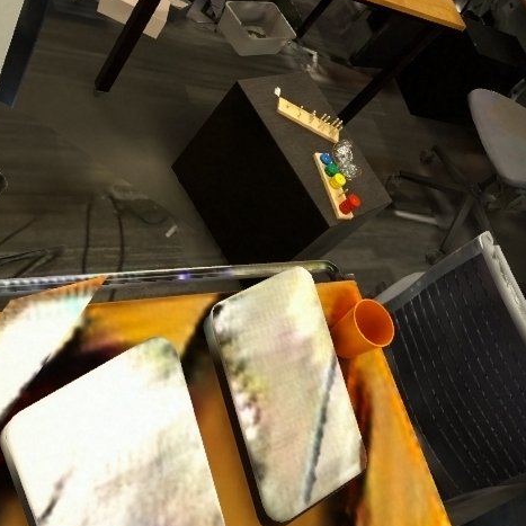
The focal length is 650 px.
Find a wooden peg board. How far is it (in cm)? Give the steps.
Pixel: (302, 116)
Endpoints: (277, 101), (338, 131)
Size in pixels = sqrt((338 - 277)**2 + (131 - 101)**2) = 68 px
Actual size ~ 20.5 cm
Depth = focal length * actual size / size in pixels = 650 * 20.5 / 68 = 196.0 cm
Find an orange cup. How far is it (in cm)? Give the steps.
Pixel: (354, 333)
Endpoints: (353, 306), (368, 351)
Size in pixels = sqrt((368 - 353)**2 + (351 - 306)**2) = 47 px
Actual size ~ 7.2 cm
Depth = focal length * actual size / size in pixels = 650 * 7.2 / 47 = 99.6 cm
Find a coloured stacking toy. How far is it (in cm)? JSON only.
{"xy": [336, 197], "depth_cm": 183.5}
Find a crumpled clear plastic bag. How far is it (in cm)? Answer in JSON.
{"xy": [344, 158], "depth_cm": 191.8}
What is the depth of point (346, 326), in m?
0.977
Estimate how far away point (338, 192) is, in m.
1.853
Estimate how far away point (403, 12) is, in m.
2.243
